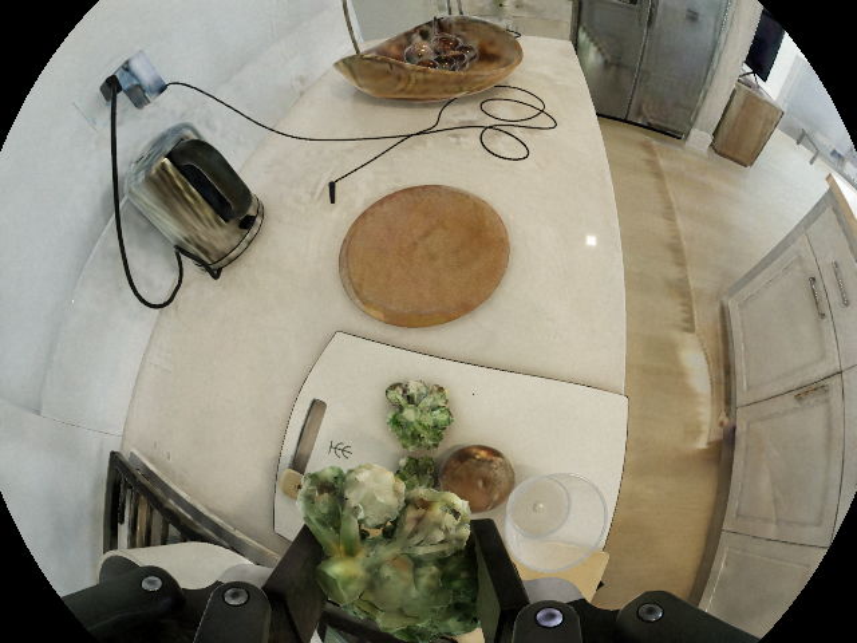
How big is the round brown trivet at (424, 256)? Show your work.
Real size ≈ 18.8 cm
Edges: (339, 256), (508, 256)
Apparent size = 508 - 339 = 169 px
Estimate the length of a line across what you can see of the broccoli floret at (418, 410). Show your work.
Real size ≈ 5.5 cm
Edges: (416, 380), (422, 447)
Apparent size = sqrt((422 - 416)^2 + (447 - 380)^2) = 67 px
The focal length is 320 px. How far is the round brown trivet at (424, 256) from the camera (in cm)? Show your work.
Distance from the camera = focal length * real size / apparent size = 320 * 18.8 / 169 = 35.6 cm
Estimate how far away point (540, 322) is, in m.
0.290
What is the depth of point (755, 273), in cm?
82.1
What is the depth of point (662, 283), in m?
1.234
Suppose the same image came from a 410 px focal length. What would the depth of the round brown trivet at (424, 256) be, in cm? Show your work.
Distance from the camera = focal length * real size / apparent size = 410 * 18.8 / 169 = 45.6 cm
